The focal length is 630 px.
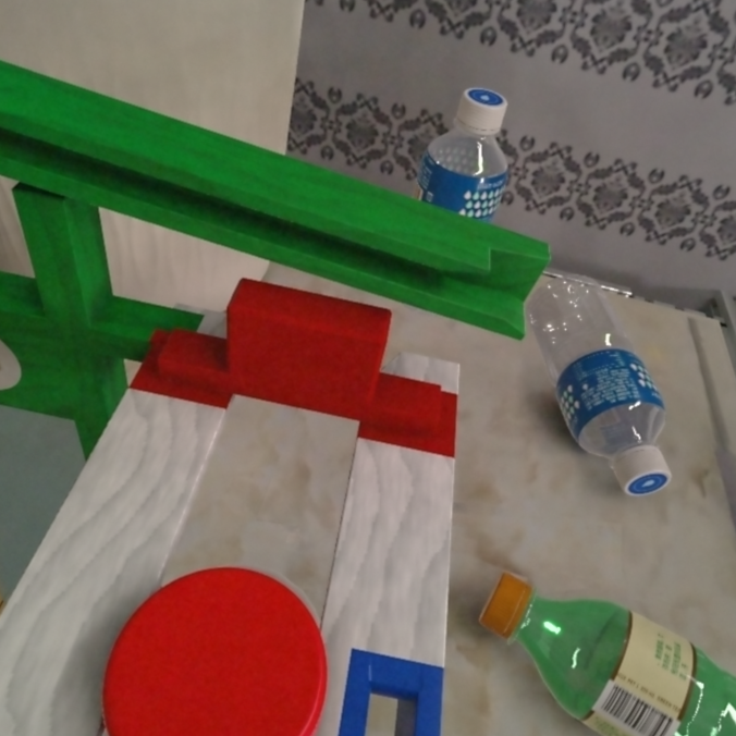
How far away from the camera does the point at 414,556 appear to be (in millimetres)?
111

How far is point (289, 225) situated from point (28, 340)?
71 mm

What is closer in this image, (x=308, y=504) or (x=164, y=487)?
(x=164, y=487)

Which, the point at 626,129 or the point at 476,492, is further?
the point at 626,129

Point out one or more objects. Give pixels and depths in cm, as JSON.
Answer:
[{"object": "green plastic bottle", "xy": [711, 725], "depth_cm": 27.7}, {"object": "clear plastic bottle", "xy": [565, 321], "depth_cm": 45.7}, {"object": "red block", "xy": [319, 348], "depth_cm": 11.7}]

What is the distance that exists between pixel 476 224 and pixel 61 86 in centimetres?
7.7

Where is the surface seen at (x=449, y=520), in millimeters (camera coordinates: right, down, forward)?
(15, 29, 118)

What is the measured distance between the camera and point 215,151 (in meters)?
0.11

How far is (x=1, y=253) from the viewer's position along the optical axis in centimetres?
42.0

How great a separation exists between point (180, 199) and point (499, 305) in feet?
0.20

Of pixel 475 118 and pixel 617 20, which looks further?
pixel 617 20

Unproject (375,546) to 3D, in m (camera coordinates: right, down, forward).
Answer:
(0.001, 0.032, 0.112)

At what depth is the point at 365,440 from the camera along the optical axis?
12.7cm

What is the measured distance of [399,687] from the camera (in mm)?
96

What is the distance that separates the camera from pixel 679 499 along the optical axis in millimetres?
430

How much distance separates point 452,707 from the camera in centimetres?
31.5

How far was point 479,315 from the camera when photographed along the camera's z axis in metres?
0.12

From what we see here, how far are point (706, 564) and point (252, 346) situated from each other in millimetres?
386
